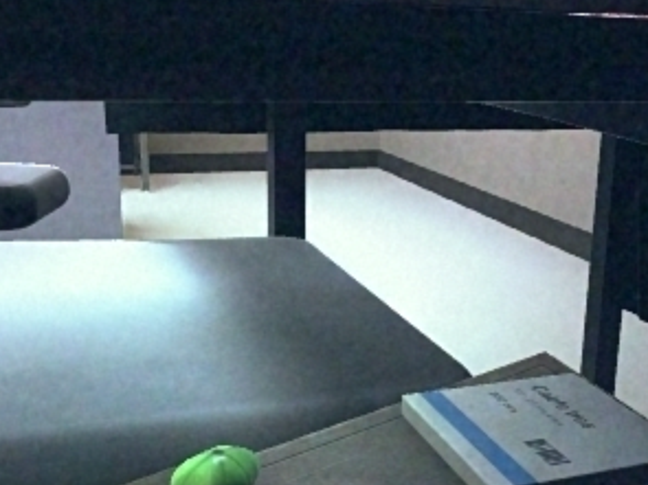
the flat carton at (508,466) vs point (88,80) closest: Point (88,80)
range to point (113,117): 54.7 inches
lens-to-point (264,23) distance: 7.1 inches
estimated 3D distance, point (605,174) to the flat carton at (508,466): 49.7 inches
